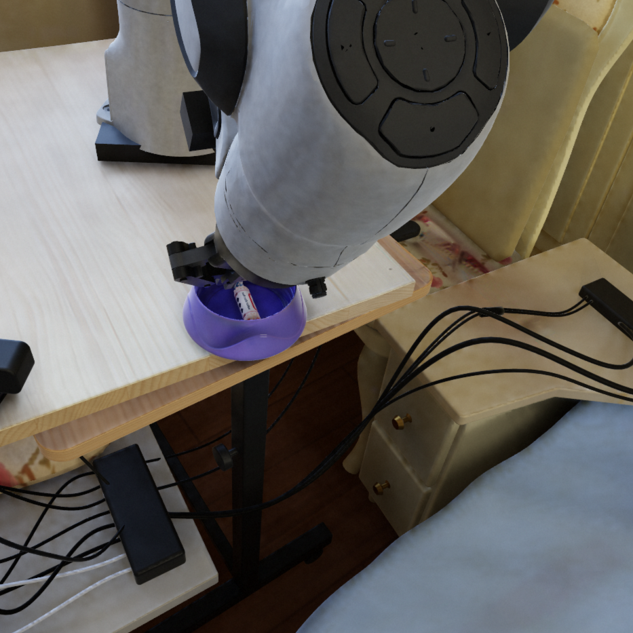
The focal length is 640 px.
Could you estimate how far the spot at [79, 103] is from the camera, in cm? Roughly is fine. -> 77
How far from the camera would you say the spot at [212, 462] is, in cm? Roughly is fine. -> 124
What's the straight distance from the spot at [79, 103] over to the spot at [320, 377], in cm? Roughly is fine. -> 80
